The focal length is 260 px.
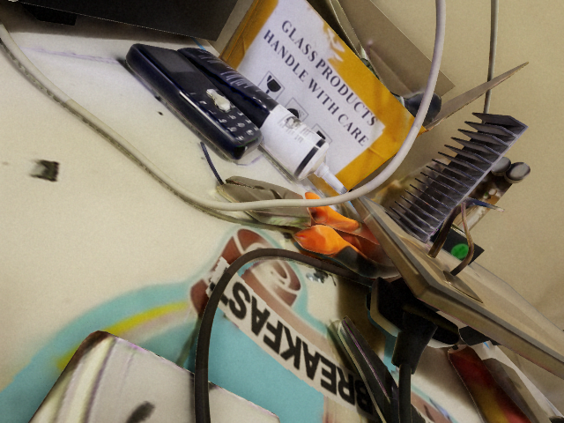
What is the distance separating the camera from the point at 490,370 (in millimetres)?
224

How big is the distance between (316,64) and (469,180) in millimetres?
149

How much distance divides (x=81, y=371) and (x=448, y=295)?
5.41 inches

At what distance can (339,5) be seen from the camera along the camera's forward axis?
9.45 inches

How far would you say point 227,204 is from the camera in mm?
129

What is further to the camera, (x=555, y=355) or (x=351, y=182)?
(x=351, y=182)

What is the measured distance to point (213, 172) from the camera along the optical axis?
0.506 ft

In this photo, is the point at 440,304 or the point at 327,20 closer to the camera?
the point at 440,304

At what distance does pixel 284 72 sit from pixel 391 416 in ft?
0.798

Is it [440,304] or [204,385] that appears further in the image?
[440,304]

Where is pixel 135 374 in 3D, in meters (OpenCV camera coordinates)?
(-0.042, 0.046, 0.073)

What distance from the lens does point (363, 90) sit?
0.670ft

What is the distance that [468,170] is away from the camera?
19.8 cm

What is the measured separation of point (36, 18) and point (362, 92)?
0.202m

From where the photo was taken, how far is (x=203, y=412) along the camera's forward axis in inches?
2.91

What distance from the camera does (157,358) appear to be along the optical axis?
79mm

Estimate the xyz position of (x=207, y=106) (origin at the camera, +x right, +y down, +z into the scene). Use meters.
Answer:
(-0.048, -0.068, 0.165)
